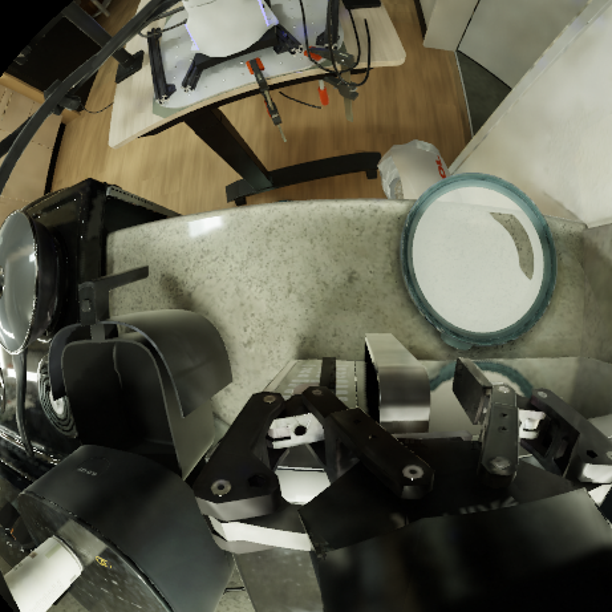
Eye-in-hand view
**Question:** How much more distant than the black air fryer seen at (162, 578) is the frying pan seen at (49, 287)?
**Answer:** 21.9 centimeters

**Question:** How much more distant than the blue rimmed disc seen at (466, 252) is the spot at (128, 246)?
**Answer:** 8.6 centimeters

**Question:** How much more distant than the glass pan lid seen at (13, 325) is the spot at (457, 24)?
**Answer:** 53.5 centimeters

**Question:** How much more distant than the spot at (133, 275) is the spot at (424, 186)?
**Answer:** 53.5 centimeters

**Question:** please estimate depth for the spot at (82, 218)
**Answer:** 41.4 centimeters

